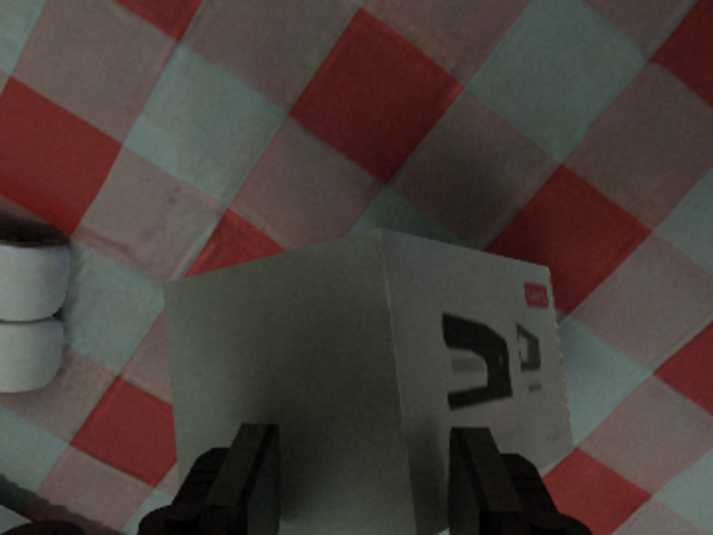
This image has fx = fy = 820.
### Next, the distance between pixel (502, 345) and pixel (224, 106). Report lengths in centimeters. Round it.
Around 12 cm, point to point.

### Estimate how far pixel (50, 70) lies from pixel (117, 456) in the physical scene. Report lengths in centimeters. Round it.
Best guess: 15 cm.

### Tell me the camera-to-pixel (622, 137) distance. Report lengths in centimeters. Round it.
I'd say 26 cm.

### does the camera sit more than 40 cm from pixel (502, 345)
no

